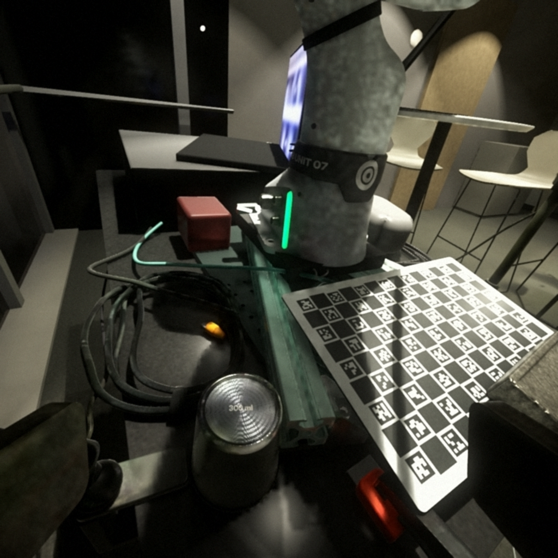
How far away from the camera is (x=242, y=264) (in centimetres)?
46.0

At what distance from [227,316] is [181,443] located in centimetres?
13.8

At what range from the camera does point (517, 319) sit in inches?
13.38

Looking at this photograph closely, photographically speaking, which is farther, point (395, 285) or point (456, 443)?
point (395, 285)

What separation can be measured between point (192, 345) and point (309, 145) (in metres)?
0.267

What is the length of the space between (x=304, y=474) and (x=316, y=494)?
0.051 feet

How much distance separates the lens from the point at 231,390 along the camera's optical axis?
19.7 cm

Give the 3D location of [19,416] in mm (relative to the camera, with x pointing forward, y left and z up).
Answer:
(937, 881, -466)

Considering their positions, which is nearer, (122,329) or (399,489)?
(399,489)

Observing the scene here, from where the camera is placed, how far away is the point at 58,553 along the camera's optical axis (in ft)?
2.268

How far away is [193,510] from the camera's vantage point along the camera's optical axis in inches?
7.52

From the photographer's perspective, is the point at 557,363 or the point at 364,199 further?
the point at 364,199

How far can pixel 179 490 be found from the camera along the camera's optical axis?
0.655 feet

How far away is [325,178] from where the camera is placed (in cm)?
32.3

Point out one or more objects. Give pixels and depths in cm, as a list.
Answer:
- red box (205, 218): 44.3 cm
- cable coil (232, 322): 32.5 cm
- checkered calibration board (395, 384): 23.9 cm
- metal cup (237, 424): 17.8 cm

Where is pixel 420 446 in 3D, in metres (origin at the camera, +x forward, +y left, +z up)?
(0.203, -0.104, -0.123)

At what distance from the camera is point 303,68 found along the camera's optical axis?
52.7cm

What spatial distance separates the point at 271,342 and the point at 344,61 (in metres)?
0.283
